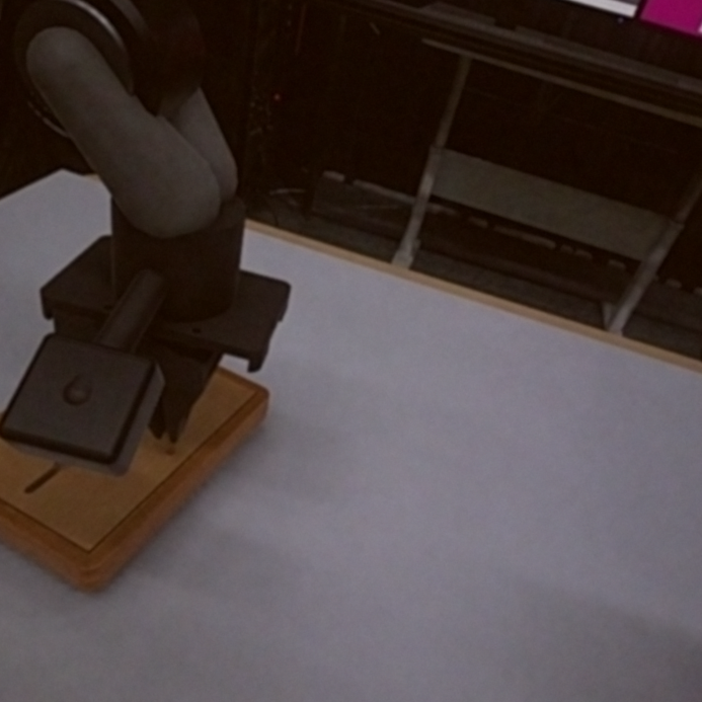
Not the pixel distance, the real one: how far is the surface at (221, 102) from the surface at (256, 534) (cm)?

It comes to 162.6cm.

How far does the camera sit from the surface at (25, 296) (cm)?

Around 48.9cm.

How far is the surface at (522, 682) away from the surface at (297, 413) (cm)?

About 23.2cm, straight-line.

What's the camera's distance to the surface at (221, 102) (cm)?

The depth is 171.8cm.

